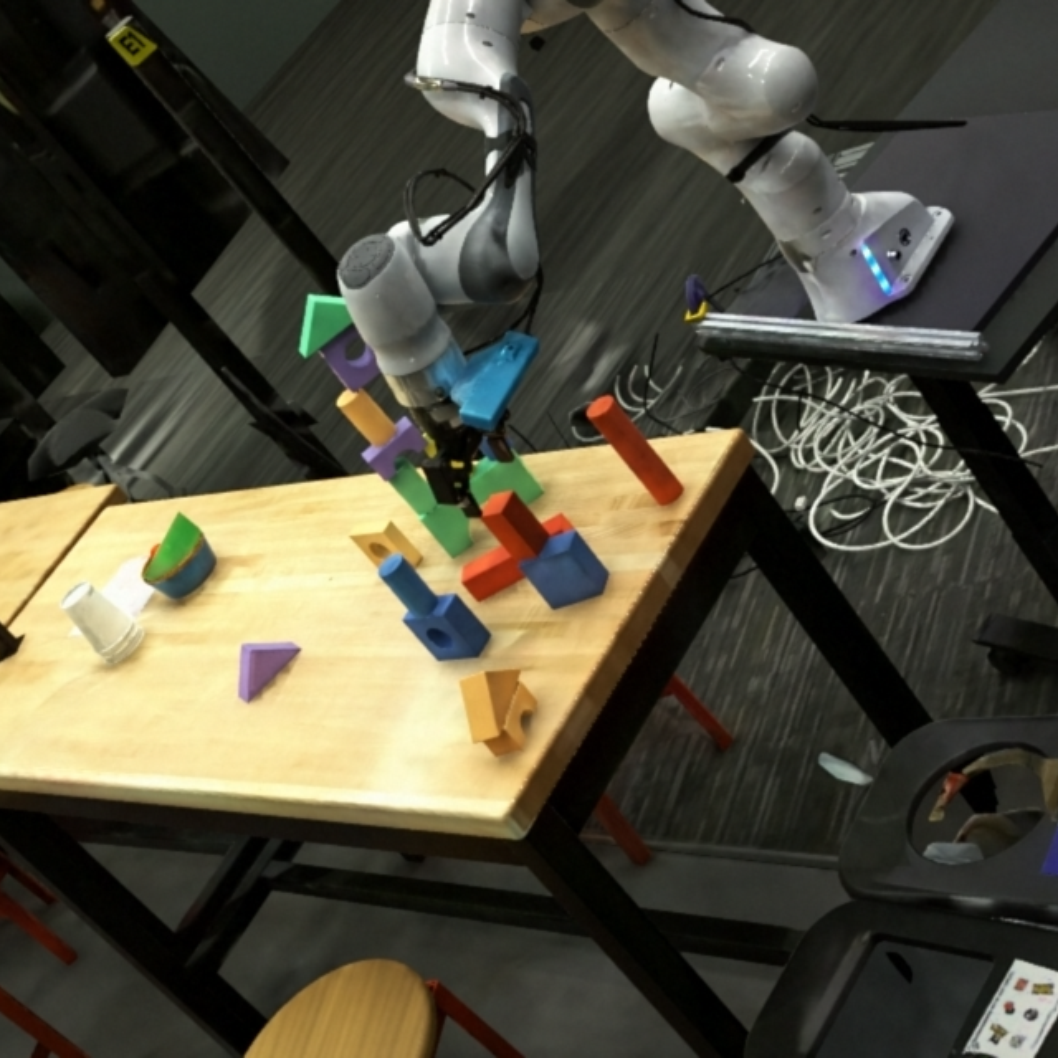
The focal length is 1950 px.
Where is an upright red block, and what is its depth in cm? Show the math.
Pixel: (511, 536)
Endpoints: (491, 497), (538, 554)
Span in pixels = √((538 - 491)² + (554 - 497)²) = 74 px
Real span ≈ 8.7 cm
Depth = focal length × real span / span in pixels = 1950 × 8.7 / 74 = 229.3 cm
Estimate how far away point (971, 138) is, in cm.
275.6
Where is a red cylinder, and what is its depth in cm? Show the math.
Pixel: (629, 447)
Endpoints: (595, 400), (675, 500)
Span in pixels = √((675 - 595)² + (500 - 400)²) = 128 px
Real span ≈ 15.8 cm
Depth = focal length × real span / span in pixels = 1950 × 15.8 / 128 = 240.7 cm
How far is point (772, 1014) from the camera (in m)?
2.278
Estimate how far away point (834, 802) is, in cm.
325.9
